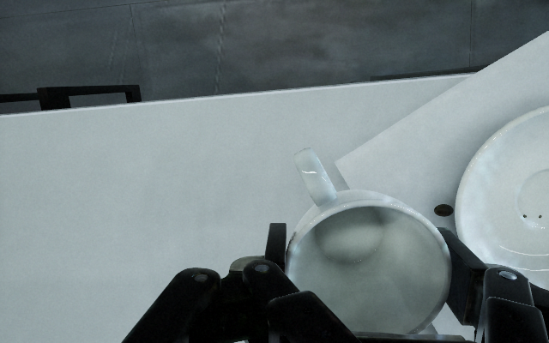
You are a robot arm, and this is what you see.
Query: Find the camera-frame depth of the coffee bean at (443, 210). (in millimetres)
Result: 234 mm
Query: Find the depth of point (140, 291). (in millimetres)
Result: 266 mm
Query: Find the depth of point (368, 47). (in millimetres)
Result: 1031 mm
